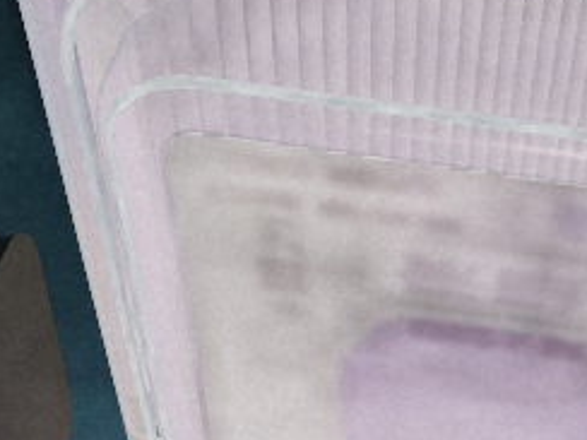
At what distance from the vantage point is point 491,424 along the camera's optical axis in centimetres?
10.7

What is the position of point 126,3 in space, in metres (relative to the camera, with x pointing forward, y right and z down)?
(0.092, -0.011, -0.015)

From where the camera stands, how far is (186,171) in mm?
91

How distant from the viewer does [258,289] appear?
10.0cm

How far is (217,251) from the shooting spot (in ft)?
0.318

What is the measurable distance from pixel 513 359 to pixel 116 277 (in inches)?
1.40

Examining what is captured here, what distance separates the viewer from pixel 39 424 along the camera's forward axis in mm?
103

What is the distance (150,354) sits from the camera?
110mm

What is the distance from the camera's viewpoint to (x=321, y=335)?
10.2 cm

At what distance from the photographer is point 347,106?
0.274 feet

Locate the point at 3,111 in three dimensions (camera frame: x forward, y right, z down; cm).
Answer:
(12.2, -2.5, -1.0)
